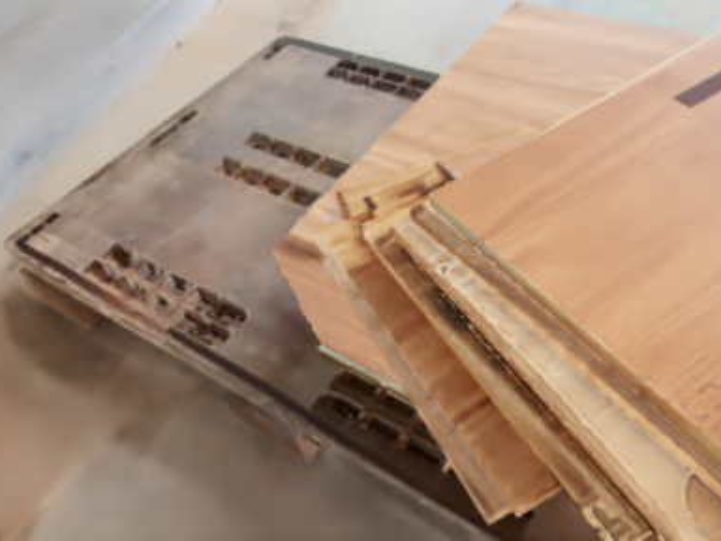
Seen from the camera, the spot at pixel (x=98, y=85) lies at a depth of 6 ft.
The spot at pixel (x=76, y=284) is at a depth of 3 ft.
The distance between the lens and the spot at pixel (x=276, y=98) is 4 ft.
Measured from the camera, the spot at pixel (x=183, y=92) is 5 ft away.
Between the spot at pixel (x=53, y=30) and the spot at pixel (x=124, y=295), the one closer to the camera is the spot at pixel (x=124, y=295).
